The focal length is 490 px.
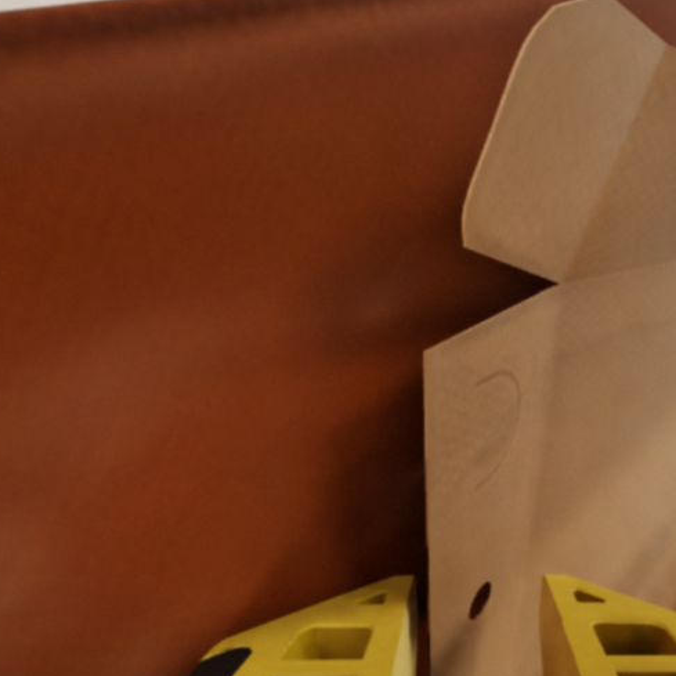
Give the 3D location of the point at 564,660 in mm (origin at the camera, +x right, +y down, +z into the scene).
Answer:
(32, 46, 54)

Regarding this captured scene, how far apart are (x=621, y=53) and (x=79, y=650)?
93 mm

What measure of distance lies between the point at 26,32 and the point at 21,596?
0.162 feet

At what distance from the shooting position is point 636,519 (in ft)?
0.450

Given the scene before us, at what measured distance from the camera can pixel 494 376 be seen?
0.234ft

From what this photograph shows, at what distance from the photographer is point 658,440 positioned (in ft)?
0.421

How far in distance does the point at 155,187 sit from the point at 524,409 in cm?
6.1

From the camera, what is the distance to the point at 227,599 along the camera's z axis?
0.066 metres

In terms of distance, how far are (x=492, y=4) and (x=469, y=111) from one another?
0.012 metres

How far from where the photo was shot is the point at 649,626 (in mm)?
54

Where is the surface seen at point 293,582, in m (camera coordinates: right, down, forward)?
(-0.006, 0.038, 0.071)

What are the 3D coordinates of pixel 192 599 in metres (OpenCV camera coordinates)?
(-0.018, 0.035, 0.064)

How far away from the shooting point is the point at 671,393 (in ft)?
0.406

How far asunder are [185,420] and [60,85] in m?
0.030

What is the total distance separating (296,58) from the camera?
0.202ft

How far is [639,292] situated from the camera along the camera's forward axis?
0.098 metres

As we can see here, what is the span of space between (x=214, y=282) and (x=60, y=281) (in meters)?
0.013

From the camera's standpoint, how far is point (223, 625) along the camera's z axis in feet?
0.218
